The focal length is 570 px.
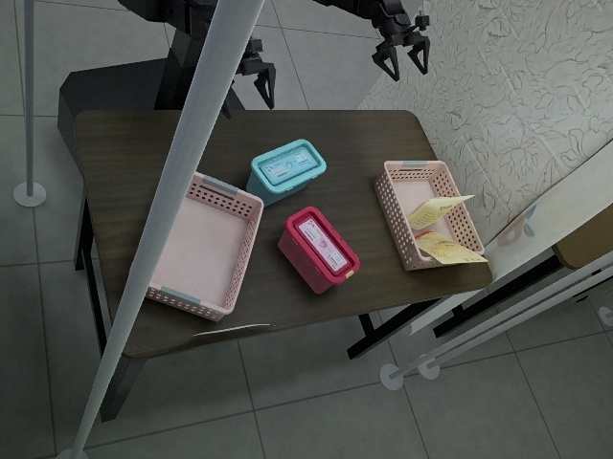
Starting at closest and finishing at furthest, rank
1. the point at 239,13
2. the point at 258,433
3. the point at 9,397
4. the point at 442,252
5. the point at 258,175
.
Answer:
the point at 239,13, the point at 258,175, the point at 442,252, the point at 9,397, the point at 258,433

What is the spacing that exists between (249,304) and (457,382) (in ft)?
4.32

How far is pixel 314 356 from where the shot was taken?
206.8 cm

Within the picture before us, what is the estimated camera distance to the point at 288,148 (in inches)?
53.69

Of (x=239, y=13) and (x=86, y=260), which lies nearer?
(x=239, y=13)

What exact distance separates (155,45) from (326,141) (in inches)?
51.19

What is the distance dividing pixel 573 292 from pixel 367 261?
2.106 feet

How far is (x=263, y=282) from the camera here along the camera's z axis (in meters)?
1.28

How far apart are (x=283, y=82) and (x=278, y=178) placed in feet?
4.91

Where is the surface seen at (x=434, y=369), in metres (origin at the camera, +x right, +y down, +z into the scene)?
(0.497, 0.546, 2.225)

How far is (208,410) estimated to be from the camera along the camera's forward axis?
1.83 metres

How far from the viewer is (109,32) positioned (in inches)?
95.77

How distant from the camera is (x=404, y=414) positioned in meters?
2.09

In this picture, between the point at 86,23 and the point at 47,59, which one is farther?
the point at 86,23

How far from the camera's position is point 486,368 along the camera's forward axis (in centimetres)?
233.9

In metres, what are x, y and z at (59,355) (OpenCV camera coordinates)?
(-0.750, 0.383, 1.740)

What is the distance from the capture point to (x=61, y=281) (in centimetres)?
184.9
